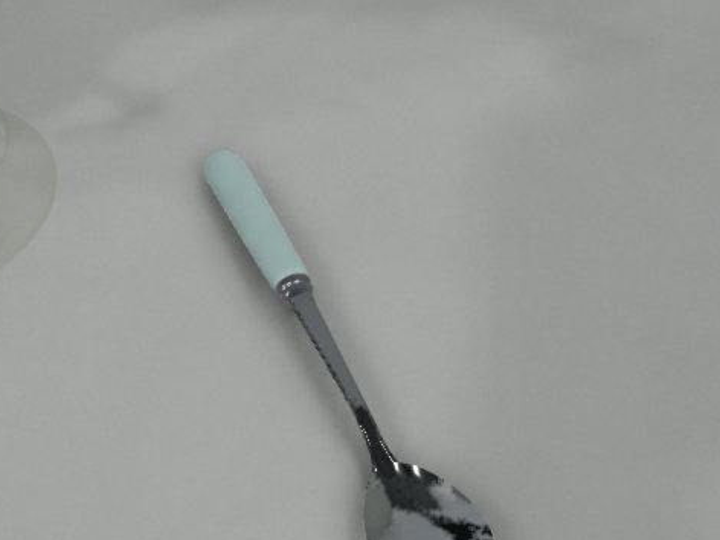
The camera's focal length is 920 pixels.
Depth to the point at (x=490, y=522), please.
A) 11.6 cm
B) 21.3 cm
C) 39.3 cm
B)
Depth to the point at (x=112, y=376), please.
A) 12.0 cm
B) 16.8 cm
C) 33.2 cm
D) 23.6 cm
D)
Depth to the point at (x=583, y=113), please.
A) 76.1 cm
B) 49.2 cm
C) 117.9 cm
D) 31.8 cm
D)
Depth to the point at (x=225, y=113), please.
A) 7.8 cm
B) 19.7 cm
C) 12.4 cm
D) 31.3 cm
D)
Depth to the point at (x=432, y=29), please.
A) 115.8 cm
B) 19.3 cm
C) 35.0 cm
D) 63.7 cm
C)
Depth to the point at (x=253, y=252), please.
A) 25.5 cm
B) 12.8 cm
A)
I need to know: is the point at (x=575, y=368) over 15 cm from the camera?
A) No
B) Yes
B)
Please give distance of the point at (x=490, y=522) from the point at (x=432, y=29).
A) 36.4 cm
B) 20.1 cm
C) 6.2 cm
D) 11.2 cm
B)
